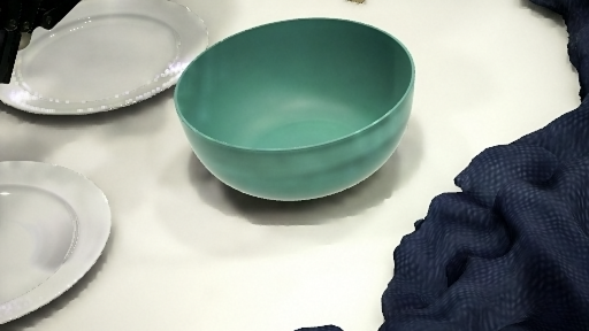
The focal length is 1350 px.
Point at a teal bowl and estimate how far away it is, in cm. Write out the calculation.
Location: (305, 72)
Edges: (184, 132), (414, 86)
Span in pixels = sqrt((414 - 184)**2 + (132 - 86)**2) = 235 px
Real span ~ 17.2 cm
Depth = focal length * real span / span in pixels = 1350 * 17.2 / 235 = 98.8 cm
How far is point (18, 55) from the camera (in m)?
1.140
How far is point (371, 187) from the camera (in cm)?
94.4
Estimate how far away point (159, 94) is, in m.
1.077
